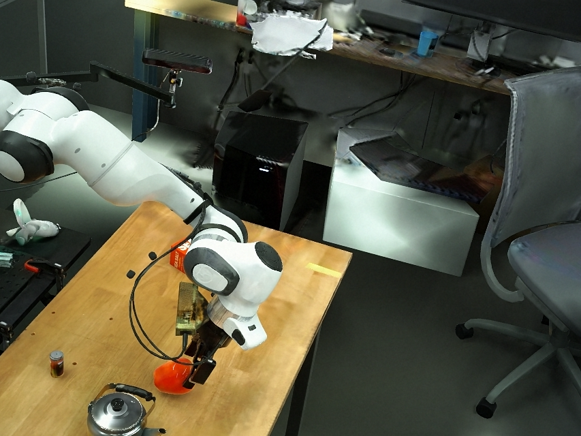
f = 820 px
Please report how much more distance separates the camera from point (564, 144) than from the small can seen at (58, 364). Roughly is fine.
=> Roughly 1.1 meters
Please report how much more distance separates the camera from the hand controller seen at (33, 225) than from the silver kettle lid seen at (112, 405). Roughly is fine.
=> Roughly 0.5 meters
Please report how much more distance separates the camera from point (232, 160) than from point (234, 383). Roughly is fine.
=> Roughly 1.7 meters
